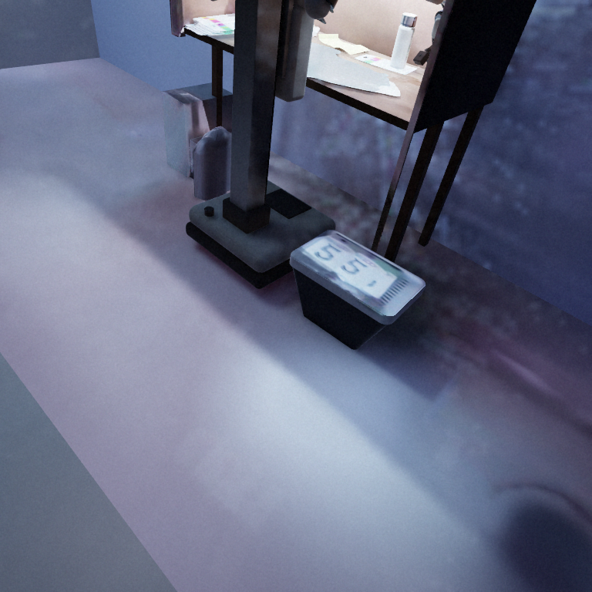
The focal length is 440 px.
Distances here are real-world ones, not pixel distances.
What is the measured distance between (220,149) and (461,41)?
1196 mm

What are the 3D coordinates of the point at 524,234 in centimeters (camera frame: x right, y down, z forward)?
(100.5, -26.9, 191.9)

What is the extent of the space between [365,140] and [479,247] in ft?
2.58

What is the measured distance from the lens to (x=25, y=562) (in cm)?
101.2

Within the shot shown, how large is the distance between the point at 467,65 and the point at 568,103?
1.641 ft

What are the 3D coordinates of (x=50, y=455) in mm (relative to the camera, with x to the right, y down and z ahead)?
(-674, 437, 1199)

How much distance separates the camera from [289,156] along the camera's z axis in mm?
2673

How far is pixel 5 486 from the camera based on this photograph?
1127 mm

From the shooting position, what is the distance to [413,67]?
6.060ft

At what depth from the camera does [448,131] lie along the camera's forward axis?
1.95 metres

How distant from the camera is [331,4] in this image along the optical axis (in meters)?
1.25

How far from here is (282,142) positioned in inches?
104.67

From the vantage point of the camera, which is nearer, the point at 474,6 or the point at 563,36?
the point at 474,6

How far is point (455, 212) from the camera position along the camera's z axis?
2094mm

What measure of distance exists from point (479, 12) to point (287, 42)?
0.57 metres

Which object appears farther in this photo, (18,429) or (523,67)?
(523,67)

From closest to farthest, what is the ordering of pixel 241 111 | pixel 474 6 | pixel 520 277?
pixel 474 6 < pixel 241 111 < pixel 520 277

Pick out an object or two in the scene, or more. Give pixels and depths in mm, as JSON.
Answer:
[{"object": "bottle", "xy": [399, 55], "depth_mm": 1763}, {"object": "header card", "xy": [374, 62], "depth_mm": 1833}, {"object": "plastic tub", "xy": [335, 290], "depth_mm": 1491}, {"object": "flat grey sheet", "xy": [332, 69], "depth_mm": 1631}, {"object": "large box", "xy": [179, 117], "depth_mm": 2189}]
